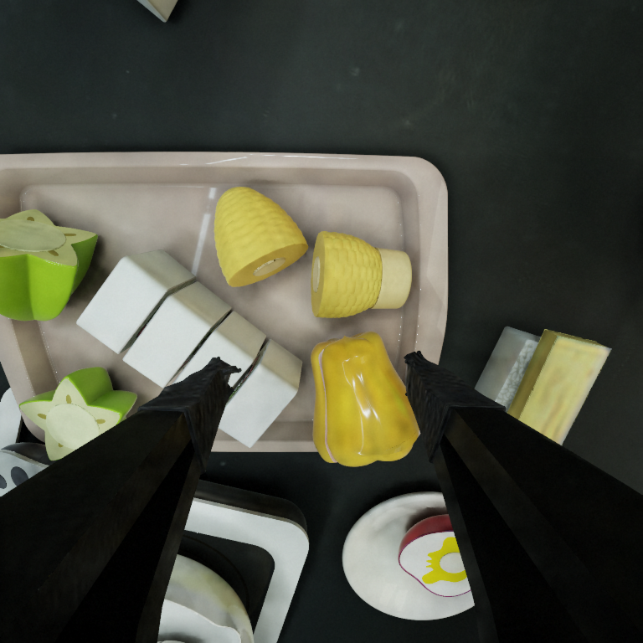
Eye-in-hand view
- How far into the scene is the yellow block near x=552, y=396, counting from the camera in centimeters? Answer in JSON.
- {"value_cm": 16.0}
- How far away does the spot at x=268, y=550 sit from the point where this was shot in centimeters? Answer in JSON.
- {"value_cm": 18.5}
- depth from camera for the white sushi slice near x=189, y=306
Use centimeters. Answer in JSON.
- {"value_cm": 14.6}
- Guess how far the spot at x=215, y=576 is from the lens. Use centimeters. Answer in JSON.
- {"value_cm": 17.3}
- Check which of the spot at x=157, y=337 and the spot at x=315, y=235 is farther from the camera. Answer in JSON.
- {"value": "spot at x=315, y=235"}
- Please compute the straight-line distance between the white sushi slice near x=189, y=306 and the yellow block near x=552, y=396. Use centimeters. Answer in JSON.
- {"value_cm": 16.7}
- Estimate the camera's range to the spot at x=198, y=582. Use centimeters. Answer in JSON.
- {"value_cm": 16.3}
